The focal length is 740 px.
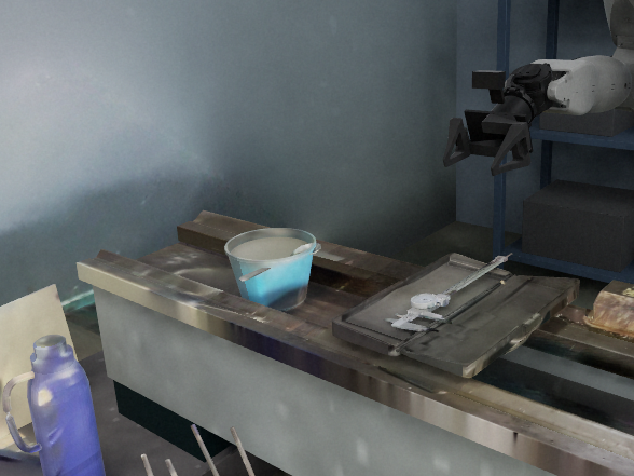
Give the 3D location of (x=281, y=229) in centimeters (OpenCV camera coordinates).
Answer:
(-6.3, -1.6, 133.3)

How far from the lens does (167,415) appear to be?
1.420 m

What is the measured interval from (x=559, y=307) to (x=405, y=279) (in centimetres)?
23.3

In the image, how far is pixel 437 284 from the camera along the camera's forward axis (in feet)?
3.853

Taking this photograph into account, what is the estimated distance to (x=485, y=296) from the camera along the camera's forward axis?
1.118 meters

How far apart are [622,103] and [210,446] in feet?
3.342

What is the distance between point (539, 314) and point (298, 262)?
1.301ft

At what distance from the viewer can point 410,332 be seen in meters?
1.031

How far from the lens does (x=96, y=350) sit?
6.731ft

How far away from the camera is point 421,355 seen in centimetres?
95.8

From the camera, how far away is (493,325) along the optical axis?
103.9cm

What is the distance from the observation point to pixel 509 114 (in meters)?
1.095

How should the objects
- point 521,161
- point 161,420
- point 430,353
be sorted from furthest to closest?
point 161,420, point 521,161, point 430,353

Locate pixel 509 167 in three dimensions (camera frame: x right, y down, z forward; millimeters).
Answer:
(280, -102, 1076)

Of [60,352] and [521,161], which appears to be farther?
[60,352]

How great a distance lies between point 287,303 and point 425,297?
0.261 meters

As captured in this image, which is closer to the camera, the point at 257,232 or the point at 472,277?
the point at 472,277
